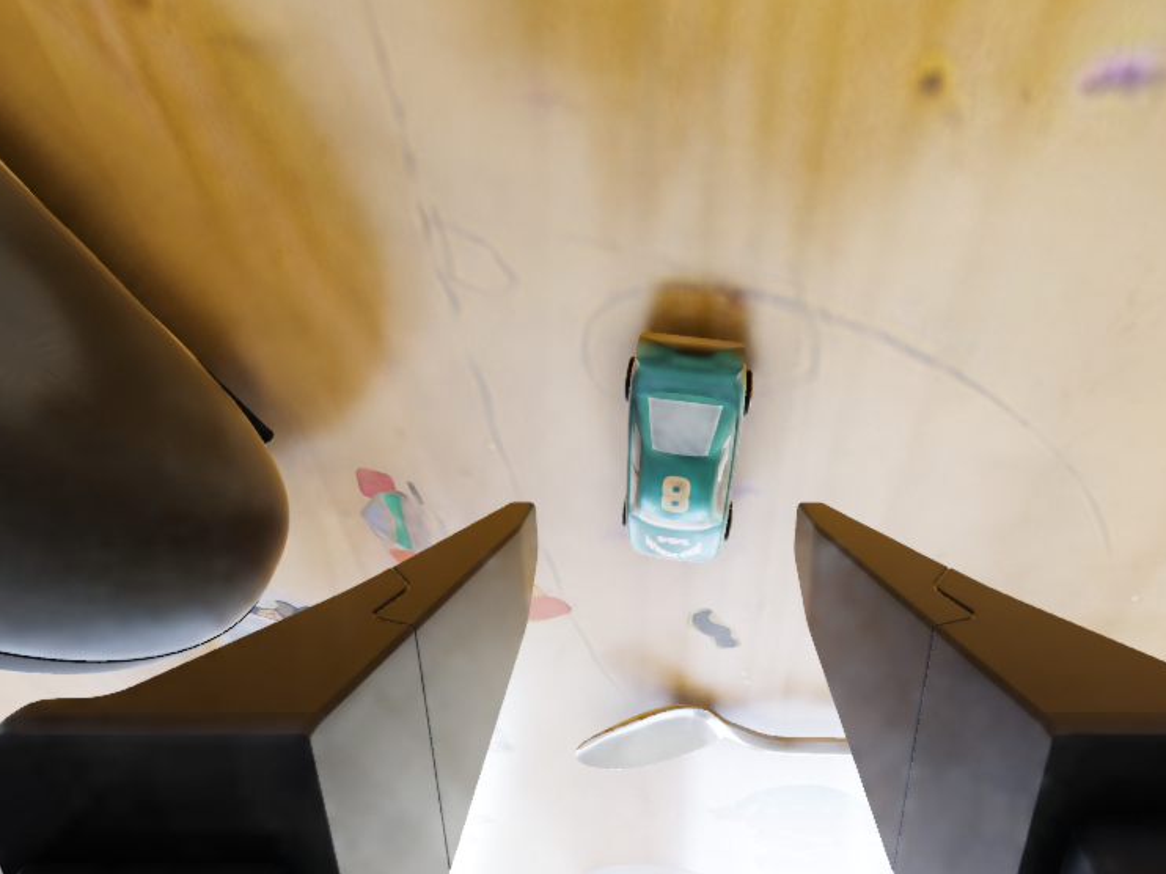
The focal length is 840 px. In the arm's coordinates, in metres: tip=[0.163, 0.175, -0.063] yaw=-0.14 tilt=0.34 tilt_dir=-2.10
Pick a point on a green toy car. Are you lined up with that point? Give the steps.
Green toy car: at (682, 431)
Where the gripper would land: (684, 402)
Error right in the picture ≈ 0.000 m
Error up in the picture ≈ -0.005 m
Picture right, in the arm's axes = (cos(yaw), sin(yaw)) = (cos(-0.14), sin(-0.14)) = (0.990, -0.140)
Picture up, in the arm's axes = (-sin(yaw), cos(yaw)) = (0.140, 0.990)
Move = error right × picture right + error up × picture up = 0.000 × (0.990, -0.140) + (-0.005) × (0.140, 0.990) = (-0.001, -0.005) m
Goal = tip + move = (0.163, 0.175) + (-0.001, -0.005) = (0.162, 0.170) m
Length of the move = √((-0.001)² + (-0.005)²) = 0.005 m
Lined up (within 0.02 m)? 0.005 < 0.02, so yes
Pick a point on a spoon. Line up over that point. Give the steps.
Spoon: at (616, 745)
Where the gripper would land: (684, 402)
Error right in the picture ≈ -0.019 m
Error up in the picture ≈ -0.168 m
Picture right, in the arm's axes = (cos(yaw), sin(yaw)) = (cos(-0.14), sin(-0.14)) = (0.990, -0.140)
Picture up, in the arm's axes = (-sin(yaw), cos(yaw)) = (0.140, 0.990)
Move = error right × picture right + error up × picture up = -0.019 × (0.990, -0.140) + (-0.168) × (0.140, 0.990) = (-0.042, -0.164) m
Goal = tip + move = (0.163, 0.175) + (-0.042, -0.164) = (0.121, 0.011) m
Length of the move = √((-0.042)² + (-0.164)²) = 0.169 m
Lined up to begin with (within 0.02 m)? 0.169 ≥ 0.02, so no
